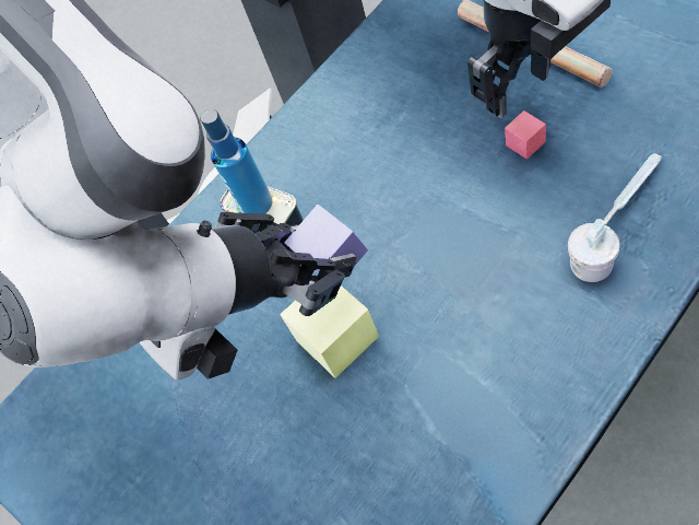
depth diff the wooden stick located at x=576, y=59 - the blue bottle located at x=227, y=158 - 0.187 m
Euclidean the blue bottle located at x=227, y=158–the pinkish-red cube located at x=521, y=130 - 0.369 m
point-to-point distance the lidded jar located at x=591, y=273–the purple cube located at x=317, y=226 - 0.318 m
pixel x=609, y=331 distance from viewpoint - 0.855 m
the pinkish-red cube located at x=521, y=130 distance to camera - 0.969 m
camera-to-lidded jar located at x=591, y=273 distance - 0.869 m
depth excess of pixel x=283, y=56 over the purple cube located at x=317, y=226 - 0.627 m
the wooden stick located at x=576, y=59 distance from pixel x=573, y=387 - 0.438 m
